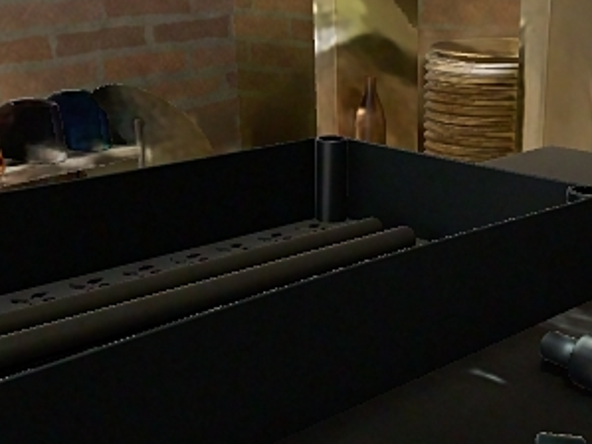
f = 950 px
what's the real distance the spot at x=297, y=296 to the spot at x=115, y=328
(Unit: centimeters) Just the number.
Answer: 10.2
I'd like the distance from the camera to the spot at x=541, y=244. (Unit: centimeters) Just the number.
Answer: 39.8
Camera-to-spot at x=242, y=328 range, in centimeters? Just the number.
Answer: 29.5
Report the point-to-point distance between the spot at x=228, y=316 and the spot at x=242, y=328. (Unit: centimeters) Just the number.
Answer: 0.7
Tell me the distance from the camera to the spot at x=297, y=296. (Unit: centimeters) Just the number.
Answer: 30.9
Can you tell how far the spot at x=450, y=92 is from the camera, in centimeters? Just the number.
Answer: 161.8
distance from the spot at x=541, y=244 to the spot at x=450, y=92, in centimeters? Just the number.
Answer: 125.2
